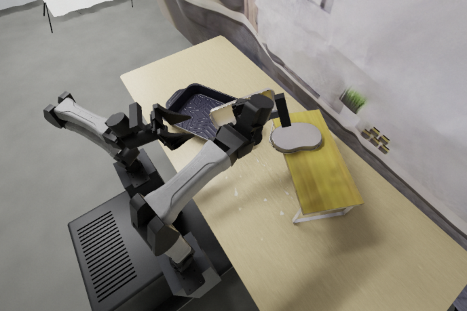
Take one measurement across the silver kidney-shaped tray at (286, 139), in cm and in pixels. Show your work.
True size: about 19.1 cm
Edge pixels: (270, 141), (320, 133)
Size in pixels = sqrt((320 - 270)^2 + (141 - 133)^2) = 51 px
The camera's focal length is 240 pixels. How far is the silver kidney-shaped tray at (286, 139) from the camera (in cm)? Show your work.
Depth = focal length * true size / size in pixels = 240 * 19.1 / 51 = 89.9 cm
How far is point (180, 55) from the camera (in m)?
1.470
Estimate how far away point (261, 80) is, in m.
1.332
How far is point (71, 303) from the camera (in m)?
1.369
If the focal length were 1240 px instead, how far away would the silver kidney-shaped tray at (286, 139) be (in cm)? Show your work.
Depth = focal length * true size / size in pixels = 1240 * 19.1 / 51 = 464.4 cm
